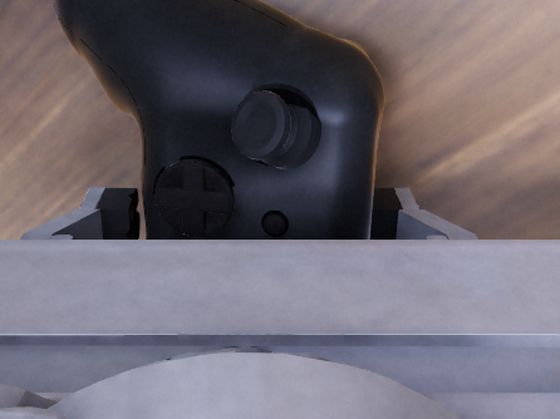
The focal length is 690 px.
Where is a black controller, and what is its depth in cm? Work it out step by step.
Location: (161, 44)
Opposite edges: (105, 94), (383, 94)
Apparent span = 383 - 105 = 278 px
True span ~ 7.8 cm
Depth = focal length * true span / apparent span = 690 * 7.8 / 278 = 19.4 cm
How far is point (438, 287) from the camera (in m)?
0.148
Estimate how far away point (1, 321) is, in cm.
13.8
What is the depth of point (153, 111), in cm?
18.5
